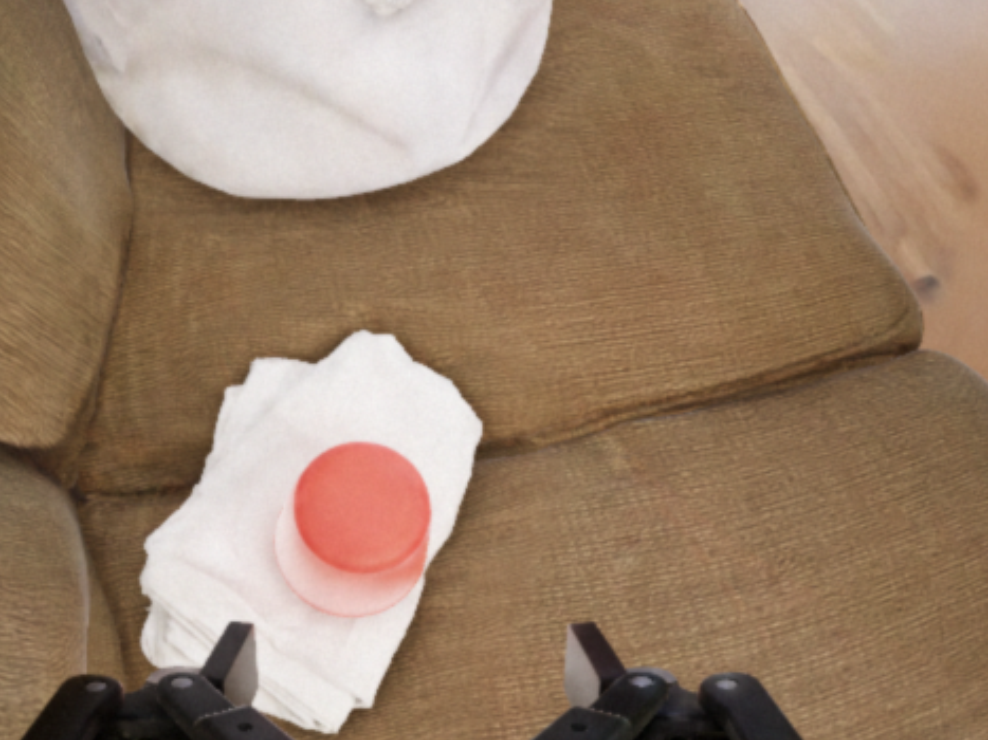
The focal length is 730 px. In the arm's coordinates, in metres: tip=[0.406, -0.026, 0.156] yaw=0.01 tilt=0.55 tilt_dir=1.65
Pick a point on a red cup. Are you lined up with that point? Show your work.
Red cup: at (345, 508)
Going straight down, the gripper lands at: (423, 682)
Offset right in the image ~ -0.028 m
Offset up in the image ~ 0.061 m
Image right, in the arm's axes = (cos(yaw), sin(yaw)) = (cos(0.01), sin(0.01)) = (1.000, 0.010)
Image up, in the arm's axes = (-sin(yaw), cos(yaw)) = (-0.010, 1.000)
Move = offset right * image right + offset up * image up = -0.028 * (1.000, 0.010) + 0.061 * (-0.010, 1.000) = (-0.029, 0.061) m
New position = tip + move = (0.406, -0.026) + (-0.029, 0.061) = (0.377, 0.035) m
Length of the move = sqrt((-0.029)**2 + 0.061**2) = 0.068 m
Lined up (within 0.02 m)? 0.068 >= 0.02, so no
